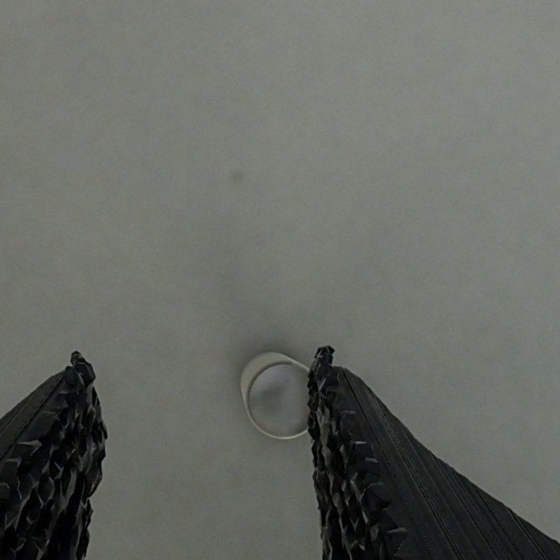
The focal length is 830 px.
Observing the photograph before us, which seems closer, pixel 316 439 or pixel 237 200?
pixel 316 439

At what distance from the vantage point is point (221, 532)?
218mm

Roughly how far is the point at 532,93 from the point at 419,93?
0.102 feet

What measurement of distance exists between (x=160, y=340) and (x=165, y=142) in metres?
0.05

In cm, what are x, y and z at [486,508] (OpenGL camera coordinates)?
(1.9, -2.1, -7.9)

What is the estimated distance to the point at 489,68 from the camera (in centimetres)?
23.0

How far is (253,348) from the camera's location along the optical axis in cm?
22.1

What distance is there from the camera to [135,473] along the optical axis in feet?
0.71

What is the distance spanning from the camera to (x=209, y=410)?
0.22 metres

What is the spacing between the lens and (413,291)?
225 mm

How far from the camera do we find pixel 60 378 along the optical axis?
113 mm

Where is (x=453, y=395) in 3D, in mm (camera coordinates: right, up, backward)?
(46, -31, -224)

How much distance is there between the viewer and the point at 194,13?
225 millimetres

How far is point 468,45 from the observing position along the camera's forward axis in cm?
23.0

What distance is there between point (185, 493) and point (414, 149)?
11.1 centimetres

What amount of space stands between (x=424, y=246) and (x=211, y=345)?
0.207 ft

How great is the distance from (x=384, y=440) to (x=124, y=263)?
13.9 cm

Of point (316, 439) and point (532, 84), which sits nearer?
point (316, 439)

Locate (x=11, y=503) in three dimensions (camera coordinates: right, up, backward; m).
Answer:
(-0.027, -0.022, -0.082)

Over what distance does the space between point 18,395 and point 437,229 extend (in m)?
0.12
